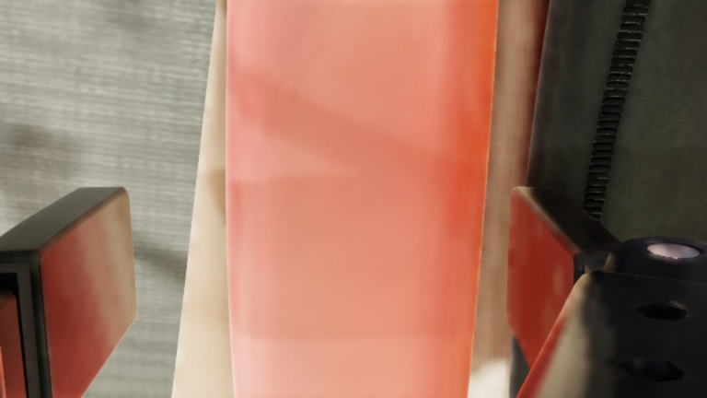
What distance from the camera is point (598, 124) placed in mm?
120

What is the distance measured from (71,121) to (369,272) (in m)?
0.824

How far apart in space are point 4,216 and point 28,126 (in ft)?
0.418

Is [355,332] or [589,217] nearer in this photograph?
[589,217]

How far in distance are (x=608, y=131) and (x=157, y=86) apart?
794 mm

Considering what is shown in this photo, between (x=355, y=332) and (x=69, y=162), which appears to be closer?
(x=355, y=332)

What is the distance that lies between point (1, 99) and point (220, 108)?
0.823 meters

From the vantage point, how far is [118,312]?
11.3cm

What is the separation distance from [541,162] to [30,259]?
79mm

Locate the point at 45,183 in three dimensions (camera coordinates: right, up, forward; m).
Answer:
(-0.358, 0.018, 0.920)

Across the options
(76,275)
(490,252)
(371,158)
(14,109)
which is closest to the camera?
(76,275)

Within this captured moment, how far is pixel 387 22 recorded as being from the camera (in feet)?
0.346

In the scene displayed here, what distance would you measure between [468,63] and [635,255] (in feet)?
0.151

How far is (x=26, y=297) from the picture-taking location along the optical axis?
0.271 ft

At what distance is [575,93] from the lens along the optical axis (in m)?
0.118

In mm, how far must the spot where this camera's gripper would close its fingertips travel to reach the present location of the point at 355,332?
17

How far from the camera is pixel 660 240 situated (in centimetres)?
7.8

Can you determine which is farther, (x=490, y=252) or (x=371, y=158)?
(x=490, y=252)

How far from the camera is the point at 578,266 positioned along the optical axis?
3.28 inches

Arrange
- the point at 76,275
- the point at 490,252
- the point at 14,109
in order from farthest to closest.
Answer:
the point at 14,109
the point at 490,252
the point at 76,275

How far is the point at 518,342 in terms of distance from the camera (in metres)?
0.113

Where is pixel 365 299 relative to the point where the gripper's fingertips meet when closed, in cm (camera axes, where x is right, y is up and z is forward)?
(0.7, -0.9, 0.4)

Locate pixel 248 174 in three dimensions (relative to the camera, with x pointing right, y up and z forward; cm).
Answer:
(-1.5, 0.4, 11.5)

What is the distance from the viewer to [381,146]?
4.53 inches

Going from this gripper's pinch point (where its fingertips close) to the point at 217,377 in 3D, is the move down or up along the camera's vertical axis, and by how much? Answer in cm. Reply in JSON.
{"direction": "down", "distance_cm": 2.9}

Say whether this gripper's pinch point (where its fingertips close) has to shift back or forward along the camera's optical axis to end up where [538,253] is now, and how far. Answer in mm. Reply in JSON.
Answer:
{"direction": "back", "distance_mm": 25}

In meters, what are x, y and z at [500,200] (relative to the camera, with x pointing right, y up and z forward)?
(0.027, 0.000, 0.146)
